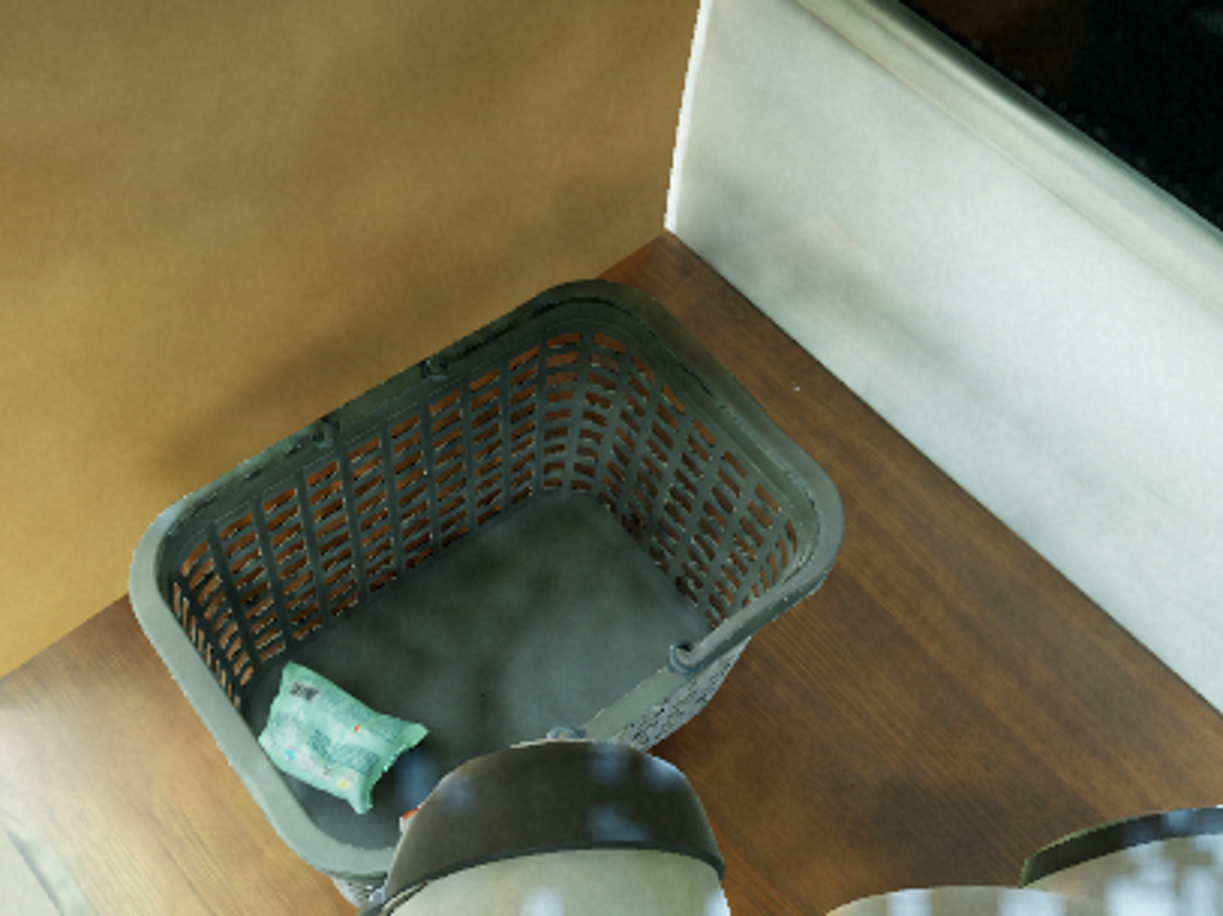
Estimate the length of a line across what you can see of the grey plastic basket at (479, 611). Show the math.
Actual size ≈ 43.7 cm
Opposite edges: (216, 738), (770, 417)
Apparent size = √((770 − 216)² + (738 − 417)²) = 640 px
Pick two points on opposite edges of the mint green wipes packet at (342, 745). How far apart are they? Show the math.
Actual size ≈ 10.4 cm
Opposite edges: (270, 709), (387, 768)
Apparent size = √((387 − 270)² + (768 − 709)²) = 131 px
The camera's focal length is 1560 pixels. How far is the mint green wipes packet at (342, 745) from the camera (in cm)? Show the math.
Depth = focal length × actual size ÷ apparent size = 1560 × 10.4 ÷ 131 = 123.8 cm
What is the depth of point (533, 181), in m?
1.345
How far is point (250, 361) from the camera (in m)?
1.227
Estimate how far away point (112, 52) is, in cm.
89.3
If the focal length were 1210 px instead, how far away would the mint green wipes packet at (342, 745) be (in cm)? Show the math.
Depth = focal length × actual size ÷ apparent size = 1210 × 10.4 ÷ 131 = 96.1 cm
